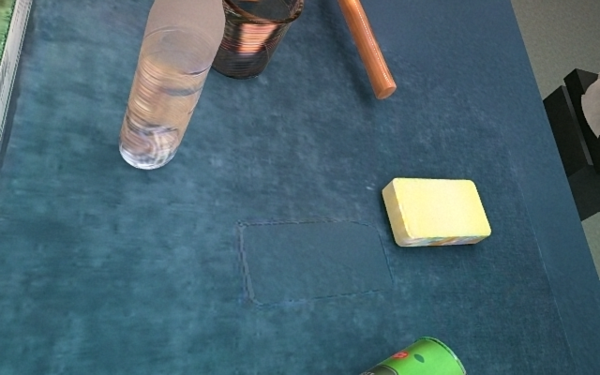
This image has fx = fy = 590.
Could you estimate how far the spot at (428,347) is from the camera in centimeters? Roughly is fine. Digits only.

51

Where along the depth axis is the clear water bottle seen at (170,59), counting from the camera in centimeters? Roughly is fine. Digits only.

42

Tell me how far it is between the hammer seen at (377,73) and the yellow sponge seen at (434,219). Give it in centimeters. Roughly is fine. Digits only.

18

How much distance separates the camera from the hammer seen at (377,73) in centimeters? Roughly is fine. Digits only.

68

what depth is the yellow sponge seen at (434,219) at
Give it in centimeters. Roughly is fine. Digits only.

62

